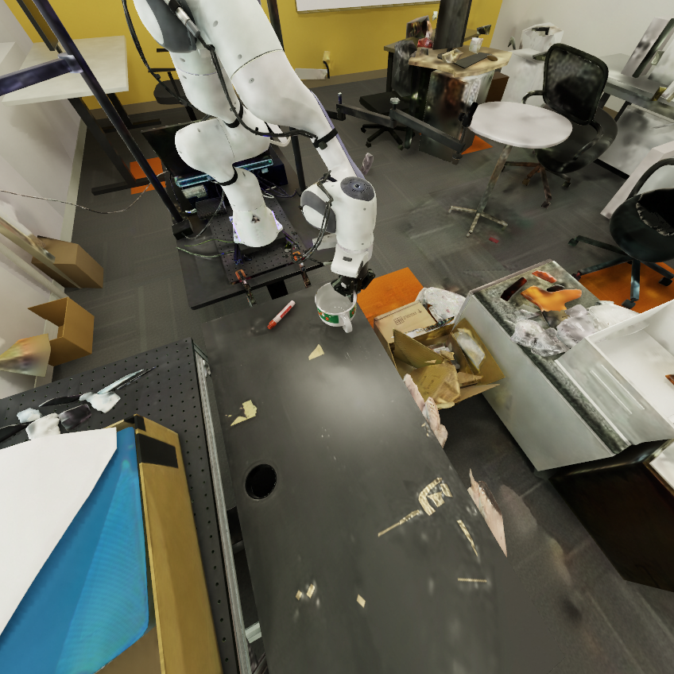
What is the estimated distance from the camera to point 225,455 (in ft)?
4.898

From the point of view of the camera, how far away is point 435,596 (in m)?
0.585

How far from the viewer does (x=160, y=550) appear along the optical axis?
0.484 meters

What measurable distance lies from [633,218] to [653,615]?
194.7cm

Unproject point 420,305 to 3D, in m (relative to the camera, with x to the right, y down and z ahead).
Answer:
(0.493, -0.190, 1.557)

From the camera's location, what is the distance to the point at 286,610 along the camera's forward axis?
0.604 m

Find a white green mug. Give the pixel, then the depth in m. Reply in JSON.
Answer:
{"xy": [337, 304], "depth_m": 0.897}

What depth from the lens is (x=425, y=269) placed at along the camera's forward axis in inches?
79.42

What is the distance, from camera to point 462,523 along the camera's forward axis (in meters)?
0.637

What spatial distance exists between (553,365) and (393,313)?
77.7 cm

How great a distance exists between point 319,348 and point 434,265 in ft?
4.952

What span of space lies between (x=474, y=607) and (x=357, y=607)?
23.2 centimetres

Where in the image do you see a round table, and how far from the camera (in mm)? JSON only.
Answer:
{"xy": [528, 134], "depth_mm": 1516}

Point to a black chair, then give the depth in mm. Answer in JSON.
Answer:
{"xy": [637, 219], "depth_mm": 1482}

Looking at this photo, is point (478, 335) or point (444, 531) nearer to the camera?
point (444, 531)

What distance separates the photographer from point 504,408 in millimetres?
1306

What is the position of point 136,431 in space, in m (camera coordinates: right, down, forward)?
(-0.346, 0.161, 0.559)

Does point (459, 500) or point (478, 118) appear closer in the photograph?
point (459, 500)

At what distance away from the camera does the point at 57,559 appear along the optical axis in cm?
47.7

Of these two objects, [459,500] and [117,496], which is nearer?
[117,496]
